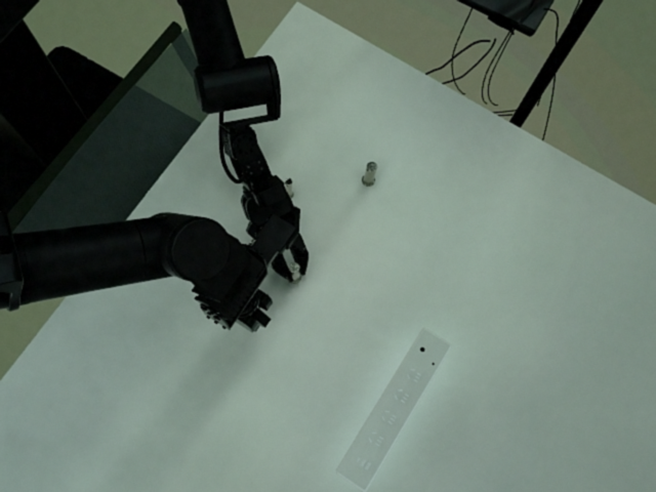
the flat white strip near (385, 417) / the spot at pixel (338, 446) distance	0.09 metres
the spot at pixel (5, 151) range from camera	1.71 metres
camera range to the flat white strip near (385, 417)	1.10 metres
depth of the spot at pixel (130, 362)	1.11 metres
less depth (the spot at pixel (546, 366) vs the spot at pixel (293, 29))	the spot at pixel (546, 366)
